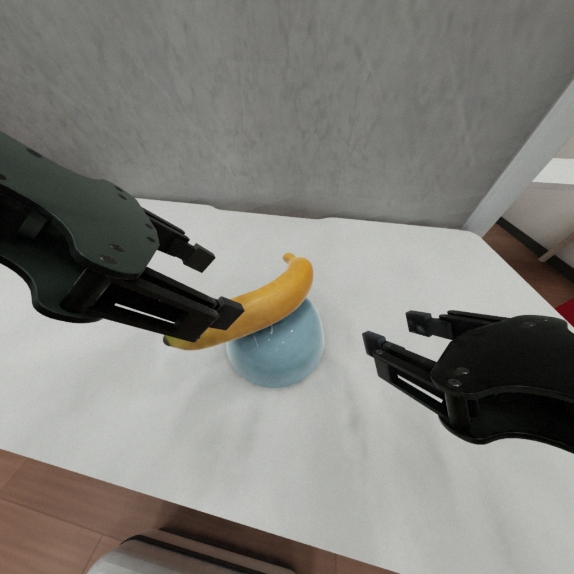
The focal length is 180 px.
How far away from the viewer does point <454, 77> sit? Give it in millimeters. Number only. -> 332
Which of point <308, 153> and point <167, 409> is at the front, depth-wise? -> point <167, 409>
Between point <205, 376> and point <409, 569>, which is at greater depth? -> point <205, 376>
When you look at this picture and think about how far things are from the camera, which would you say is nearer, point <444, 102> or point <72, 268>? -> point <72, 268>
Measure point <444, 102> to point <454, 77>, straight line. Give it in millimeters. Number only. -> 32
